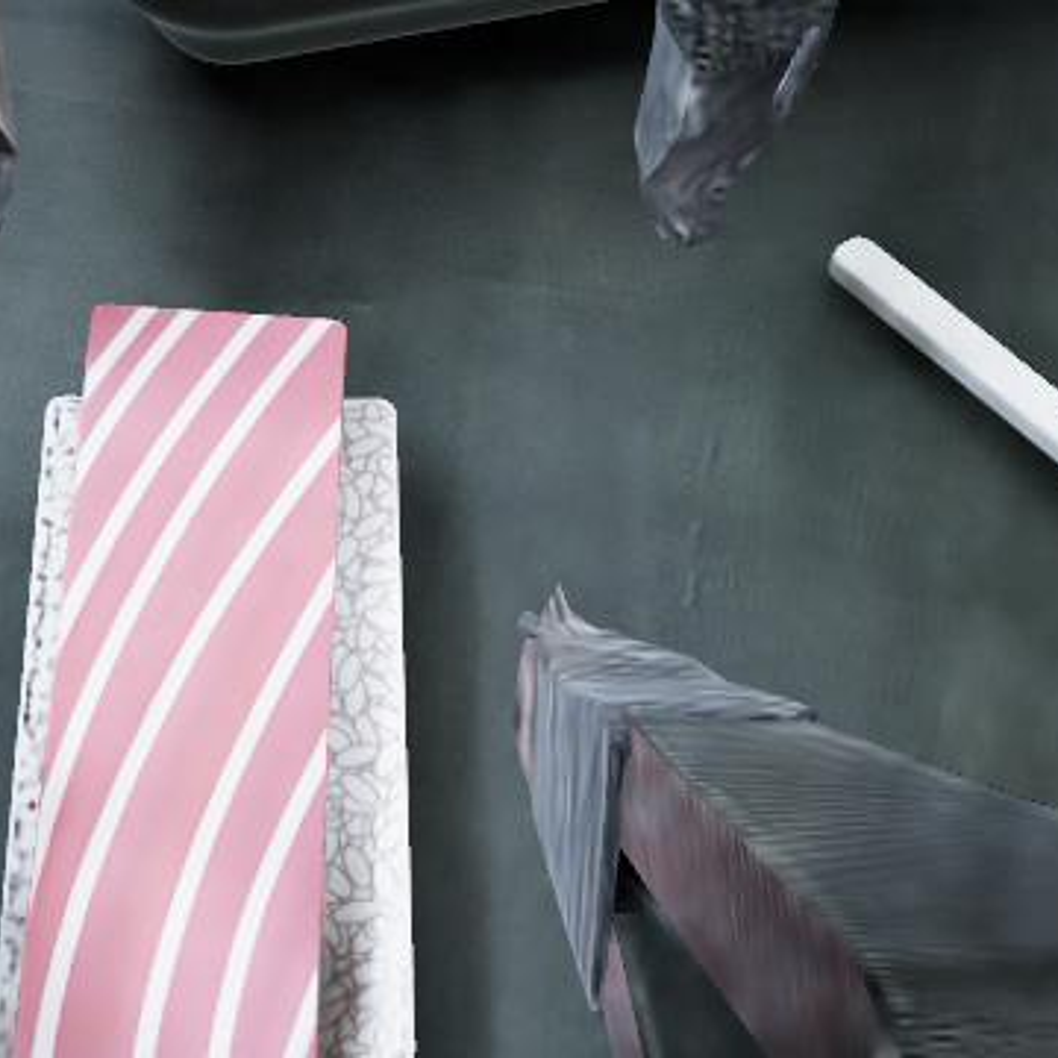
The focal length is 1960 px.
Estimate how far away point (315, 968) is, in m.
0.160
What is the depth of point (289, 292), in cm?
23.6
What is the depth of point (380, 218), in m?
0.242
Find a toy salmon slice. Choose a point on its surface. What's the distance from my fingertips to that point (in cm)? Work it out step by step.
Where the fingertips would meet: at (226, 660), depth ≈ 15.6 cm
Toy salmon slice: at (245, 492), depth ≈ 18.3 cm
Ahead = object depth − fingertip depth = 18.3 − 15.6 = 2.7 cm
Right of the fingertips ≈ 0.0 cm
Down from the fingertips ≈ -1.4 cm
Total distance = √(ahead² + right² + down²) = √(2.7² + 0.0² + (-1.4)²) = 3.0 cm
